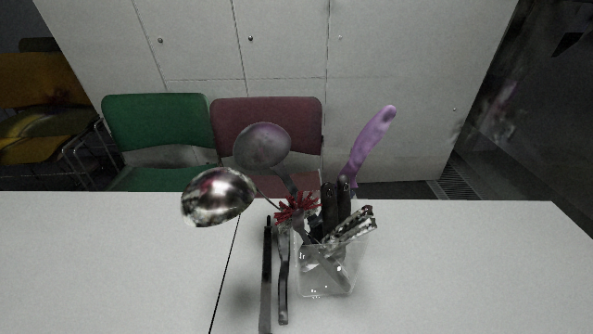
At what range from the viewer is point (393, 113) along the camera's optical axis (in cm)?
32.9

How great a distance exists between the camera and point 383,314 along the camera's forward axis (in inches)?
15.91

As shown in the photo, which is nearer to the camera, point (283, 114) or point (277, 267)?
point (277, 267)

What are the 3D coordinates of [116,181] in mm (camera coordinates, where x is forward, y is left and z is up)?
(1096, 806, -64)

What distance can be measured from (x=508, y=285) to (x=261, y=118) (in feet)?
2.998

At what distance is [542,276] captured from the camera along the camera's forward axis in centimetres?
45.2

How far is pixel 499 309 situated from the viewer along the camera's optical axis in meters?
0.408

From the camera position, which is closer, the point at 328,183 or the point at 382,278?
the point at 328,183

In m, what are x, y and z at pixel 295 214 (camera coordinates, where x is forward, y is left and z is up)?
(0.292, 0.002, -0.057)

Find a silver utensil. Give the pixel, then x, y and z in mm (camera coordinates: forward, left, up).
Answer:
[357,230], at (309, -77, -80)

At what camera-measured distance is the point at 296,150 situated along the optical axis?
3.769ft

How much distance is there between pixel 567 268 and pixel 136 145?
150.1 cm

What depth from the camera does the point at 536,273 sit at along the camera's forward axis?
0.456 meters

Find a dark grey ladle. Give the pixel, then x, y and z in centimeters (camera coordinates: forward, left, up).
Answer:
[261, 151], at (34.6, 4.9, 2.2)

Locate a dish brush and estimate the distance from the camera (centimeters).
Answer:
(289, 217), 29.6 centimeters

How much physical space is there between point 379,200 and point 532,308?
1.021 ft

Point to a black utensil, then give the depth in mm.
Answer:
(330, 206), 363 mm

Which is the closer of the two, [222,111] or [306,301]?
[306,301]

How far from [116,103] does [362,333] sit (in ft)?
4.075

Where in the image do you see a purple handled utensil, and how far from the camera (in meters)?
(380, 120), 0.333 meters

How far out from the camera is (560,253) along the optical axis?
1.597 feet

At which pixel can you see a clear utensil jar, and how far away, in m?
(316,280), 0.382 m

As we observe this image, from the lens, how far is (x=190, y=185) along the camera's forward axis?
26.7 cm
